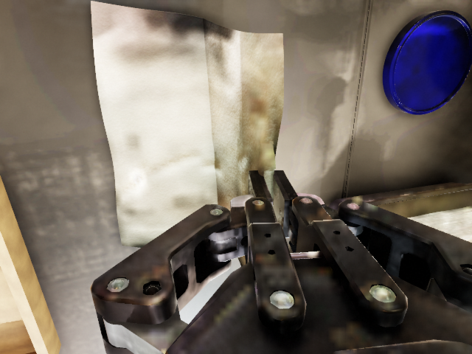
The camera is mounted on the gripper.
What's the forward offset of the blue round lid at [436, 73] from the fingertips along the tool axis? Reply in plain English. 119 mm or so.
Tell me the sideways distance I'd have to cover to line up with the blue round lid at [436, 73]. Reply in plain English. I'd say 175 mm to the right.
